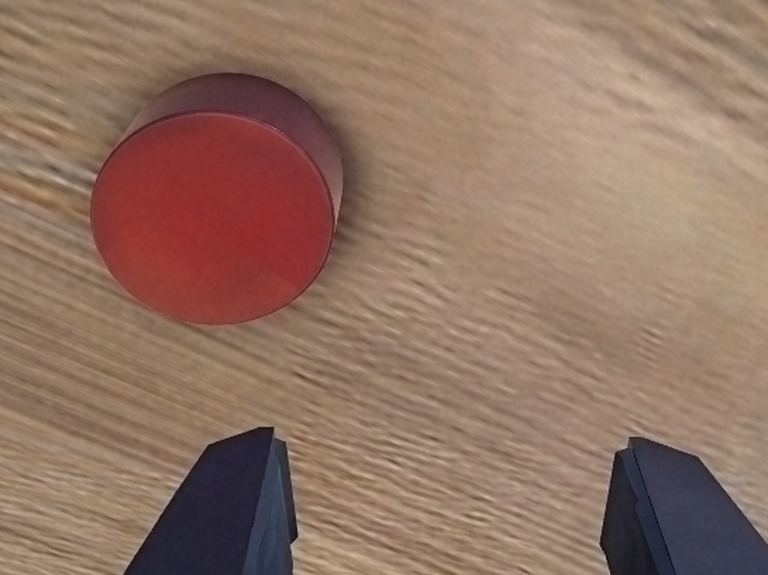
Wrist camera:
> How far from the camera would you say the red disc is?
a: 7 centimetres
b: 14 centimetres
b
> Tell me the gap between the fingertips and the surface at 694,258.
a: 12 centimetres
b: 6 centimetres
b
> depth of the surface at 130,398
a: 27 centimetres
b: 18 centimetres
c: 38 centimetres
d: 13 centimetres
b
> How far must I translate sideways so my jaws align with the red disc?
a: left by 4 centimetres
b: right by 4 centimetres
a
